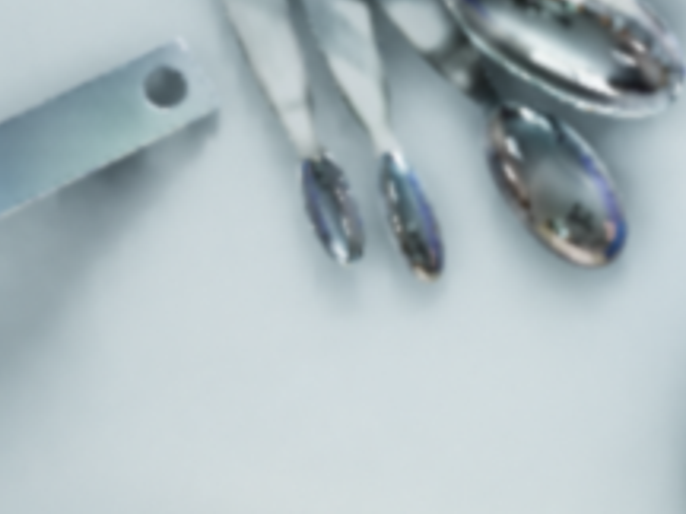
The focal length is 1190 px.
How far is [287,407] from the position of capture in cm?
26.3

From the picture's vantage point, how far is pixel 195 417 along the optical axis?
267 millimetres

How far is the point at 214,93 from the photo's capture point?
0.263 metres

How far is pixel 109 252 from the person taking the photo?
27.1 cm

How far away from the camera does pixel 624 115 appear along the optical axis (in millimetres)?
236

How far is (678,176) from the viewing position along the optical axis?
24.5 cm

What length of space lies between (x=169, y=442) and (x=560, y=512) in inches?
3.33

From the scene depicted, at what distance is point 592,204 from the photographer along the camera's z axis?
24.0 cm

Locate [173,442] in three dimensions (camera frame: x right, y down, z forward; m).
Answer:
(-0.035, 0.039, 0.268)

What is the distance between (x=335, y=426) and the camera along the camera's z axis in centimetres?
26.1

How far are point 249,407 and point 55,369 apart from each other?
4.2 cm

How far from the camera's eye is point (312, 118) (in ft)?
0.838

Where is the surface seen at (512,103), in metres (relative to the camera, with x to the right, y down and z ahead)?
(0.035, -0.032, 0.247)

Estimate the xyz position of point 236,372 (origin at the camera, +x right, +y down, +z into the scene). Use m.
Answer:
(-0.021, 0.025, 0.265)
